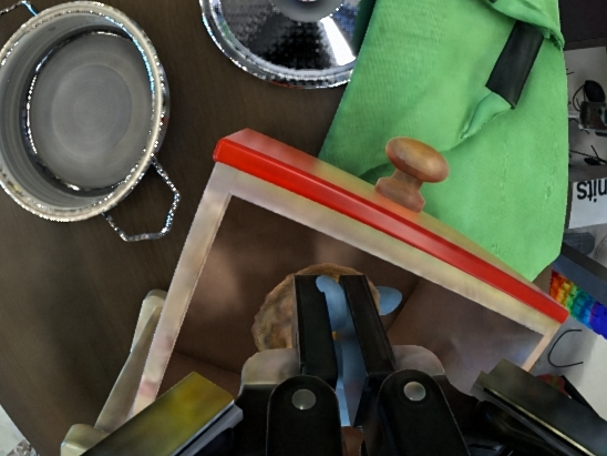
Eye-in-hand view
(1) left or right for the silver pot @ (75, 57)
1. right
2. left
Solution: 2. left
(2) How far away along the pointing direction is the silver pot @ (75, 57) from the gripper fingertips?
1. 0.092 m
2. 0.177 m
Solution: 1. 0.092 m
